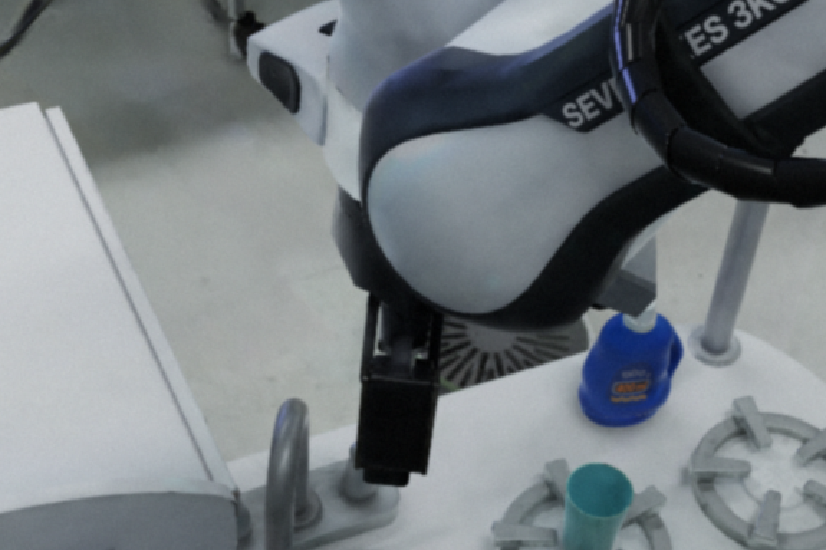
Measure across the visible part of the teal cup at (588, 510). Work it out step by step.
Physical size ≈ 4.6 cm
Edge pixels: (564, 500), (621, 525)
Apparent size = √((621 − 564)² + (525 − 500)²) = 62 px
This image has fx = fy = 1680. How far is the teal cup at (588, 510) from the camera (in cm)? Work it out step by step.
Depth = focal length × physical size ÷ apparent size = 1680 × 4.6 ÷ 62 = 124.6 cm
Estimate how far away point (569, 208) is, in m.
0.51
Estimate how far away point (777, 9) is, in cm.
44.1
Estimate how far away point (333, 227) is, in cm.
74.2
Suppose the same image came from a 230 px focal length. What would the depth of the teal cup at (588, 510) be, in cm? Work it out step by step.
Depth = focal length × physical size ÷ apparent size = 230 × 4.6 ÷ 62 = 17.1 cm
